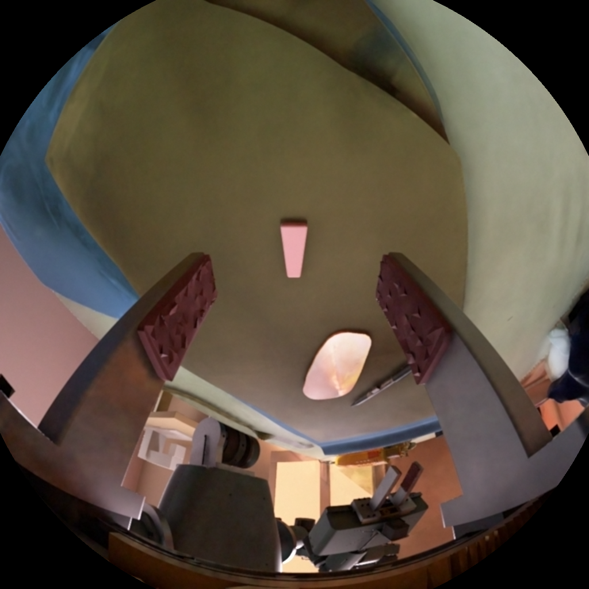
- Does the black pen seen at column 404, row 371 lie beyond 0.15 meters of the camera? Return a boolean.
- True
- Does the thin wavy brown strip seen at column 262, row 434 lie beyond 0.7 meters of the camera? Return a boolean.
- False
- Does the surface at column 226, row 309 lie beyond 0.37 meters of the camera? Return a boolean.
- False
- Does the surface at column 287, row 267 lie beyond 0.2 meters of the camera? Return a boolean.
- False
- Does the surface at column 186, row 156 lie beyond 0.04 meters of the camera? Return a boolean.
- True
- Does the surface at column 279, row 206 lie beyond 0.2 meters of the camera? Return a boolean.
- False
